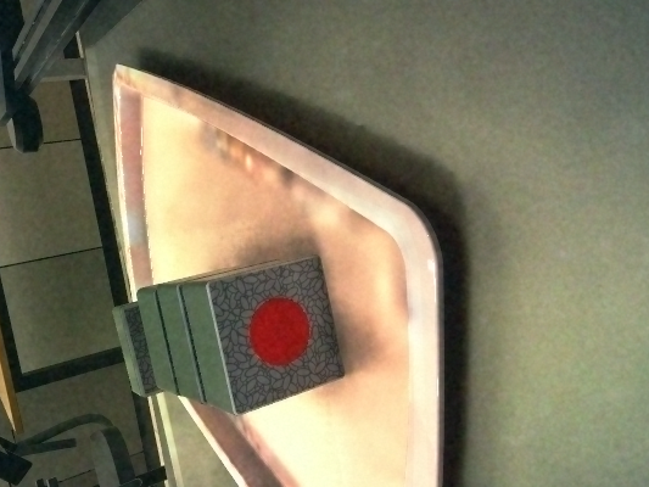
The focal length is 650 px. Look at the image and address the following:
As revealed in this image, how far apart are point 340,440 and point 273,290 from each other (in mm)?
55

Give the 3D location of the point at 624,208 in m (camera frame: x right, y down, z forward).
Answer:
(0.049, -0.006, 0.107)

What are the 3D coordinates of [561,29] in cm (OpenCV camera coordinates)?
(4.0, -3.6, 11.0)

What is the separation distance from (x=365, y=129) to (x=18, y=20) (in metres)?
0.459

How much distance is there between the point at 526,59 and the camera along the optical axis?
0.385ft

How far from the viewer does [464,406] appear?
0.151 m

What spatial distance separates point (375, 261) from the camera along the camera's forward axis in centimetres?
16.4

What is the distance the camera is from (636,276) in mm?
108

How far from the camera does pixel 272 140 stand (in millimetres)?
178

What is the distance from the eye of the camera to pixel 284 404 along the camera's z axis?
0.749 ft

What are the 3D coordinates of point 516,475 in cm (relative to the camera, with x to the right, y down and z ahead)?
(4.1, 5.0, 14.1)

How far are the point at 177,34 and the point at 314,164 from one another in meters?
0.121

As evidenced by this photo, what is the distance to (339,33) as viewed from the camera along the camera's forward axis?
163mm

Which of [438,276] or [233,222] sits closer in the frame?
[438,276]

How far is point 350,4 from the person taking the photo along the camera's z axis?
15.7 centimetres

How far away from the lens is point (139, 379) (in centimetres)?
24.3

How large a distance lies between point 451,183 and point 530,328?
3.4 cm

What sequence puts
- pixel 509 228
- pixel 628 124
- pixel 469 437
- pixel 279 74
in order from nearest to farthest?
pixel 628 124
pixel 509 228
pixel 469 437
pixel 279 74

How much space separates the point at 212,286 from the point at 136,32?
0.171 m

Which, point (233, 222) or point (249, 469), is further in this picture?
point (249, 469)

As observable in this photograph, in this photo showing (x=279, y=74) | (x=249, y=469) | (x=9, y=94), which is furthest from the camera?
(x=9, y=94)

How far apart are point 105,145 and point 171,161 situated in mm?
111

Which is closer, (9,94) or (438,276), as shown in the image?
(438,276)
